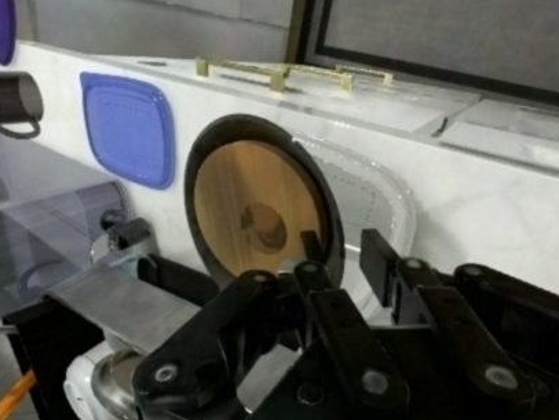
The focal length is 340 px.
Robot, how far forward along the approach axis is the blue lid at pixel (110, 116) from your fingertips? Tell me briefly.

The blue lid at pixel (110, 116): 274 millimetres.

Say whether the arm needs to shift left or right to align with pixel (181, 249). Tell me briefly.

Left.

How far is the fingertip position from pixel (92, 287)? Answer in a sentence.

The gap is 289 millimetres.

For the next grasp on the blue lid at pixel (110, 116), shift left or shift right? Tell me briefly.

Hmm, left.

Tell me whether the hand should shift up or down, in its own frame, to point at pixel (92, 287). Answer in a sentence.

The gripper should go down.

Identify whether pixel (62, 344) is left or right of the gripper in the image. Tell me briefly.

Pixel (62, 344)? left.

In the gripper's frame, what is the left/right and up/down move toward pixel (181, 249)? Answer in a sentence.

Move 139 millimetres left and 103 millimetres down.

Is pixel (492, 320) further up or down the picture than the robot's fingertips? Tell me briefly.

Pixel (492, 320) is further down in the picture.

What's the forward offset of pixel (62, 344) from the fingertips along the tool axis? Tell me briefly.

Around 144 millimetres to go.

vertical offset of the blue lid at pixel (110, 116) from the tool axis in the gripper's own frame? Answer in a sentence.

That's 53 millimetres up, gripper frame.

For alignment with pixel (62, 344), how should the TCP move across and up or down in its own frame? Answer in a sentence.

Shift 251 millimetres left and 174 millimetres down.

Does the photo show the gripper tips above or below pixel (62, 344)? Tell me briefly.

In the photo, the gripper tips are above pixel (62, 344).

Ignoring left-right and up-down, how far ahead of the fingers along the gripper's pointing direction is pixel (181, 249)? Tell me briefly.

Around 228 millimetres to go.

